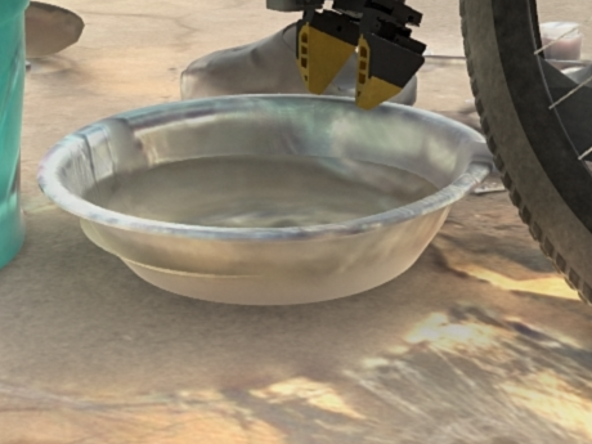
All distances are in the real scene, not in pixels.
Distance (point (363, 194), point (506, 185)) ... 0.20 metres
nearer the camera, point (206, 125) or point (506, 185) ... point (506, 185)
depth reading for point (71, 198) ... 1.05 metres
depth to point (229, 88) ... 1.52 metres
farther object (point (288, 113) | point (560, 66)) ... point (560, 66)
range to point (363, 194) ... 1.24 metres
